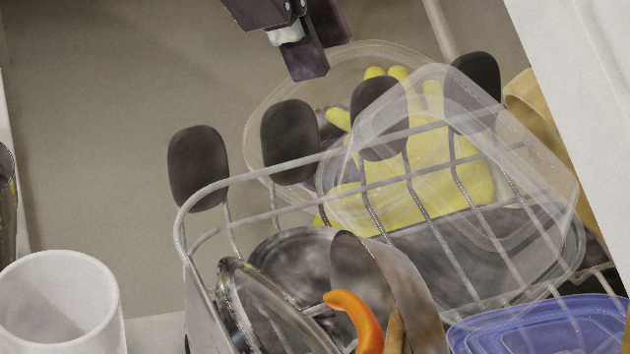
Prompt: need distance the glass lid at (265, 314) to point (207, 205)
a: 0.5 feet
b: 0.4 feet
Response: a

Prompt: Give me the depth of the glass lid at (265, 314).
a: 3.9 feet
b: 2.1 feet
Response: a

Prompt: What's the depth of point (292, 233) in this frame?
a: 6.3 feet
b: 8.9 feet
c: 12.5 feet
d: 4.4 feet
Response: d

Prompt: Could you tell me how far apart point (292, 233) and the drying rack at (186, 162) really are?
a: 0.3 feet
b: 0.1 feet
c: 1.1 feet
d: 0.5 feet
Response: a

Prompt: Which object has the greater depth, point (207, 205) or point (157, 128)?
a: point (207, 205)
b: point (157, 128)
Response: b

